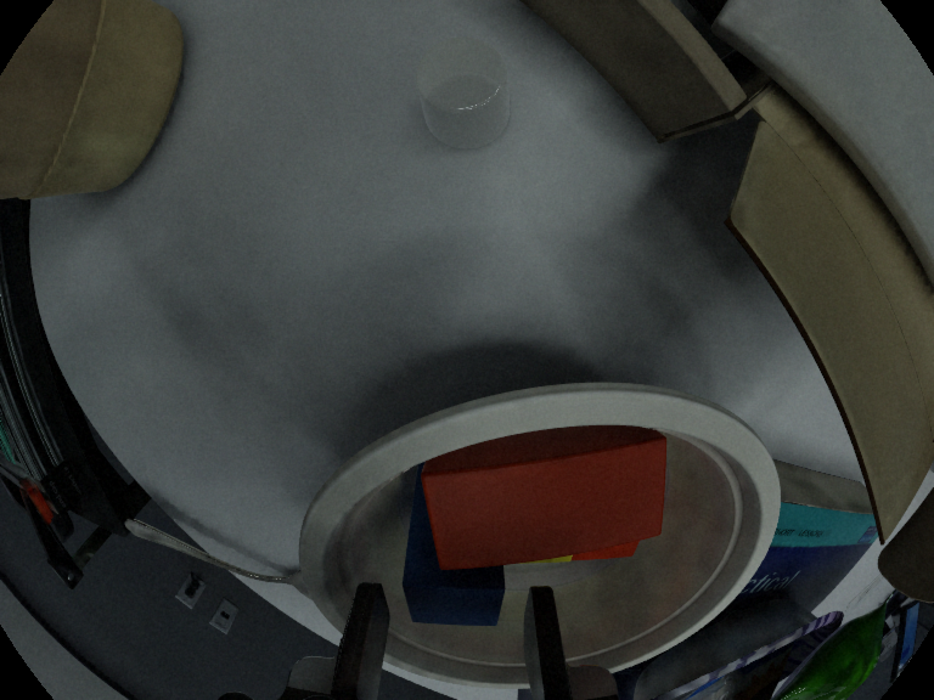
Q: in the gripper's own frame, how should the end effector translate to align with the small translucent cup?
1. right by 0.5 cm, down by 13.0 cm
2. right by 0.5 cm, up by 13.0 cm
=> 2. right by 0.5 cm, up by 13.0 cm
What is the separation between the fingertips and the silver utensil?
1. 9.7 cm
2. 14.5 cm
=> 2. 14.5 cm
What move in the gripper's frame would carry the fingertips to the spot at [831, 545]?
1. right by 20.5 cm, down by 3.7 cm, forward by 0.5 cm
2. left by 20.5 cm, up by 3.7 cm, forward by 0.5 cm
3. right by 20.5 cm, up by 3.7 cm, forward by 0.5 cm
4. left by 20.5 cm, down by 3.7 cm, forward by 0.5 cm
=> 1. right by 20.5 cm, down by 3.7 cm, forward by 0.5 cm
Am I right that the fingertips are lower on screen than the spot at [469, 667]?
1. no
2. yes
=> 1. no
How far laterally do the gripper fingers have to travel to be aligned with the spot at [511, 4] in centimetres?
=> Right by 1.8 cm.
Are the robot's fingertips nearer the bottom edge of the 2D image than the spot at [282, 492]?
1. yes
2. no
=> 1. yes
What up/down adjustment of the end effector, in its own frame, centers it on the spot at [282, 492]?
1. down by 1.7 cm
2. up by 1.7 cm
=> 1. down by 1.7 cm
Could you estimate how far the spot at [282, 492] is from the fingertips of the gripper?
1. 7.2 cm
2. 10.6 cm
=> 2. 10.6 cm
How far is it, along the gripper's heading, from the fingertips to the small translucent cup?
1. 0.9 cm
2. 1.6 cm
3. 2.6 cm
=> 3. 2.6 cm
